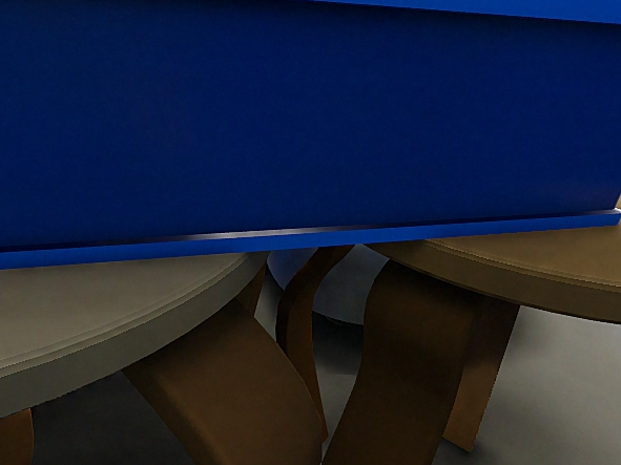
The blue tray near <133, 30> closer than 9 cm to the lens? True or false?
false
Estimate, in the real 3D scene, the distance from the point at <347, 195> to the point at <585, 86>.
roughly 11.4 cm
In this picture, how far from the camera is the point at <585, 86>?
roughly 17.4 cm
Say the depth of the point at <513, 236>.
roughly 19.4 cm
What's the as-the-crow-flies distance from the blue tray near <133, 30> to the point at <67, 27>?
roughly 1.9 cm
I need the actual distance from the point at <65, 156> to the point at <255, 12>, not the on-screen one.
roughly 8.0 cm
